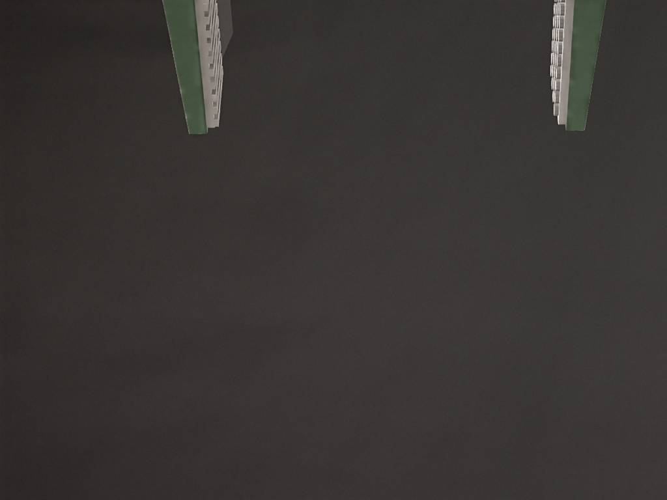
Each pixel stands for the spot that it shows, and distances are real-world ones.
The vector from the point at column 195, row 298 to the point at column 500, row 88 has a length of 0.4 metres.
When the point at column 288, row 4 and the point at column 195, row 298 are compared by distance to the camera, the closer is the point at column 195, row 298.
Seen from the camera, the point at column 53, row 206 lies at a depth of 1.9 metres.
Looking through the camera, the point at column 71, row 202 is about 1.9 metres away.
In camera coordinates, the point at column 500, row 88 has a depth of 2.0 metres.
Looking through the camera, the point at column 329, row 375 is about 1.7 metres away.
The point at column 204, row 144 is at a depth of 2.0 metres.
